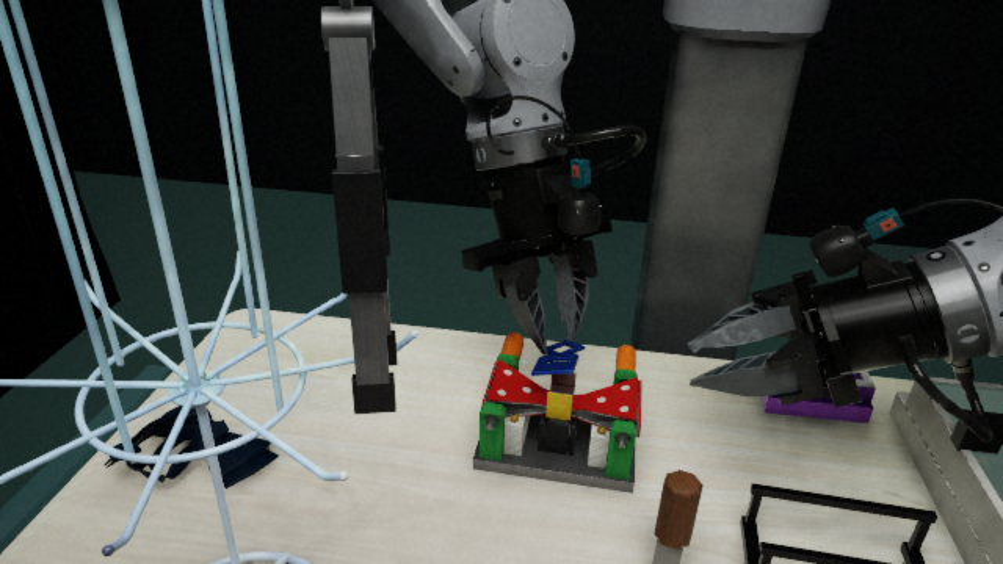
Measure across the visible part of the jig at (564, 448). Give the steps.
Physical span ≈ 12.2 cm
Edge pixels: (479, 436), (634, 458)
Span in pixels = √((634 - 479)² + (458 - 436)²) = 157 px
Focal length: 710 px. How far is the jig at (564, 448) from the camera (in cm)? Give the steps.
Distance = focal length × physical span / span in pixels = 710 × 12.2 / 157 = 55.2 cm
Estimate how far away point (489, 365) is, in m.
0.711
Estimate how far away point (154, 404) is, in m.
0.329
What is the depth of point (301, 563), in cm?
49.3
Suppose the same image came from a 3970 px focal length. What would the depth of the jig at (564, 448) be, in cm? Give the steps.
Distance = focal length × physical span / span in pixels = 3970 × 12.2 / 157 = 308.5 cm
